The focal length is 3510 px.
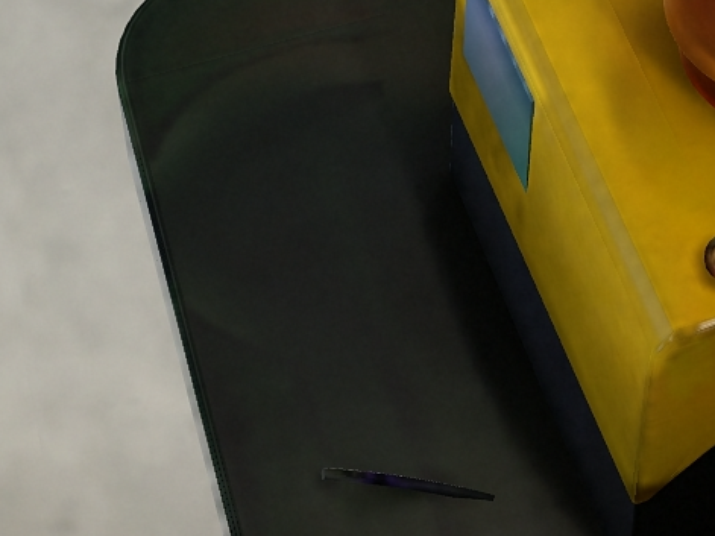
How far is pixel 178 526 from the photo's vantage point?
127.1cm

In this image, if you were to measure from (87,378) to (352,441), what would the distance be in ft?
2.74

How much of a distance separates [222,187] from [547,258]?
0.06 m

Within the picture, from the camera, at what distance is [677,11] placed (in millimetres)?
425

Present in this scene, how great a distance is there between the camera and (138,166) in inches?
19.70

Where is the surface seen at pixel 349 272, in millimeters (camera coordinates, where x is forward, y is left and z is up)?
(490, 1, -1)

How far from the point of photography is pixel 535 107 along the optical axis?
0.44 metres

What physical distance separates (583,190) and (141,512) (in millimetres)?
854

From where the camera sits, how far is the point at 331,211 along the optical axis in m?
0.49

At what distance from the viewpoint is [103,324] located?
1.32 m

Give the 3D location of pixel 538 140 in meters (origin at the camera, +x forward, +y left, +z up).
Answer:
(0.445, -0.023, 0.016)

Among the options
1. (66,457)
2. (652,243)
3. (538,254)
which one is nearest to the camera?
(652,243)

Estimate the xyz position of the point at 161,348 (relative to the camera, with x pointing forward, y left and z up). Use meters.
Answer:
(1.310, 0.073, -0.030)

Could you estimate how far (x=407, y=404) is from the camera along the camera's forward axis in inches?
18.84

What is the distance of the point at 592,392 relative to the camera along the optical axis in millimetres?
450

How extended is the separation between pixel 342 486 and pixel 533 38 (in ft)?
0.23

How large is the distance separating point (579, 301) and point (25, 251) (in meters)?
0.90

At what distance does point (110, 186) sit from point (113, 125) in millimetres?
28

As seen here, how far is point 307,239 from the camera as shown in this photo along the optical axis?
493 mm

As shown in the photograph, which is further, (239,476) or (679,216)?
(239,476)

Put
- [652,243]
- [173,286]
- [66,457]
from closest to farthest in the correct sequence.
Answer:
[652,243]
[173,286]
[66,457]

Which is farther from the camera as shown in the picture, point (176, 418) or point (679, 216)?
point (176, 418)

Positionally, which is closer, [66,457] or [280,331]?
[280,331]
